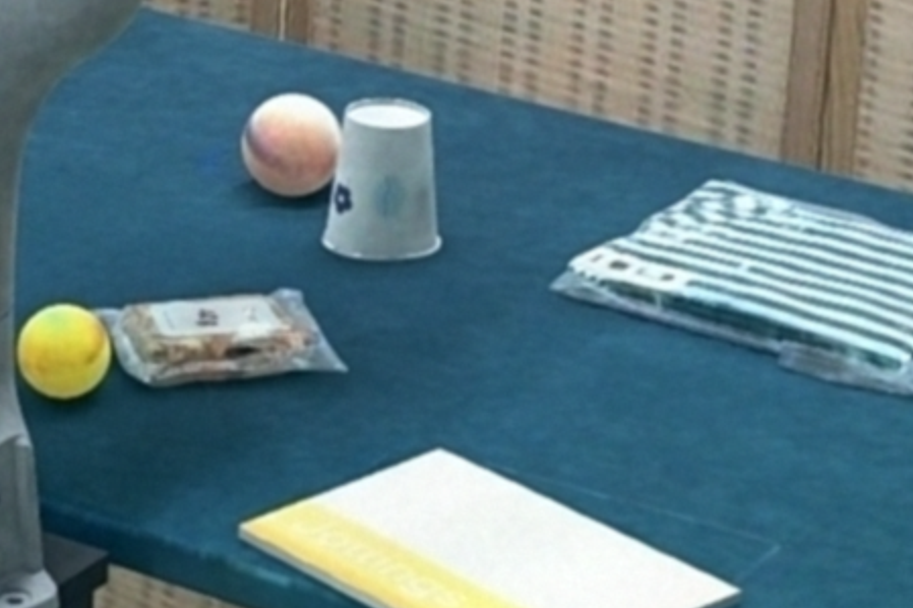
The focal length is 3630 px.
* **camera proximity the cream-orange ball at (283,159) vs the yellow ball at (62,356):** The yellow ball.
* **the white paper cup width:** 0.2 feet.
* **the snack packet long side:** 0.4 feet.
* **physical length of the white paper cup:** 0.3 feet.
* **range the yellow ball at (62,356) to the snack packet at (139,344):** 0.2 feet.
